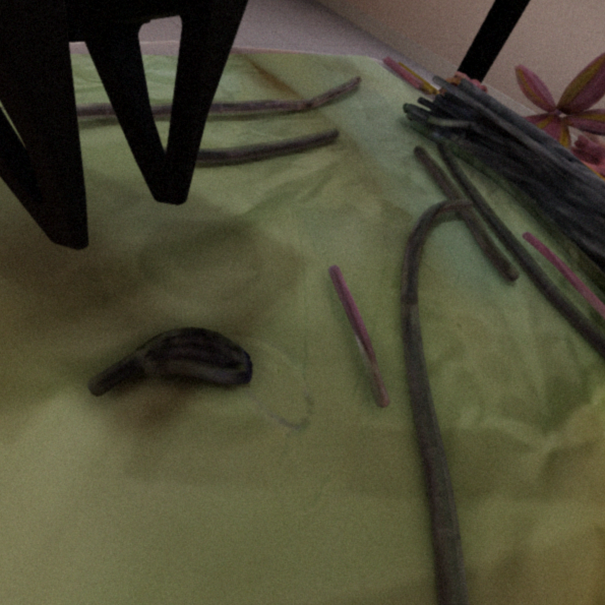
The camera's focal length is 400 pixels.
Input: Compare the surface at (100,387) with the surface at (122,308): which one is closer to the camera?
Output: The surface at (100,387)
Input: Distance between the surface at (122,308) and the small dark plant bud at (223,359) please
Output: ~47mm
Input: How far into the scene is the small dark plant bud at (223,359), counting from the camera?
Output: ~146mm
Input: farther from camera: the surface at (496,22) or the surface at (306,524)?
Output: The surface at (496,22)
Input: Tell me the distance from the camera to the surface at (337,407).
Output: ~160mm
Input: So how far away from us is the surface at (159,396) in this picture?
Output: ~139mm
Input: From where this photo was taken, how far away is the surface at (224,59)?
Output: ~118mm
